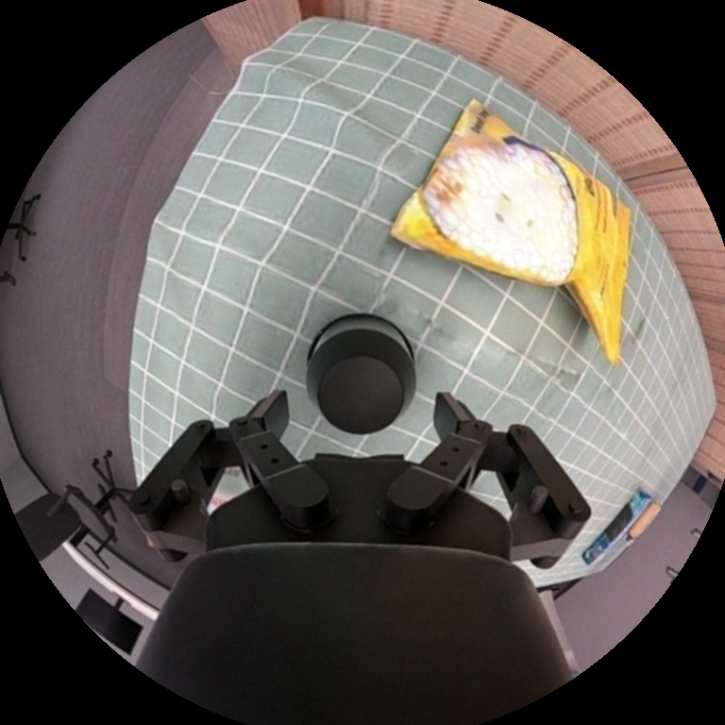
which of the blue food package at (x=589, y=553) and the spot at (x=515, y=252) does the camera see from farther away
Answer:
blue food package at (x=589, y=553)
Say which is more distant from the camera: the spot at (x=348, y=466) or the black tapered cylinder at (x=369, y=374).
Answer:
black tapered cylinder at (x=369, y=374)
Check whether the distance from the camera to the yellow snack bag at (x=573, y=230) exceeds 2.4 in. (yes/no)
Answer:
yes
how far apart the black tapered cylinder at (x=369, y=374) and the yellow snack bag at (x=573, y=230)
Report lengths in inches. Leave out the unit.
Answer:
7.3
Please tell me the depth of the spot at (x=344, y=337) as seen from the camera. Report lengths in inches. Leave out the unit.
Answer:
5.9
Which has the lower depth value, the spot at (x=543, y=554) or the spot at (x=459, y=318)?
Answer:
spot at (x=543, y=554)
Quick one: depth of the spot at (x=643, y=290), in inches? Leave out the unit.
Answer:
7.3
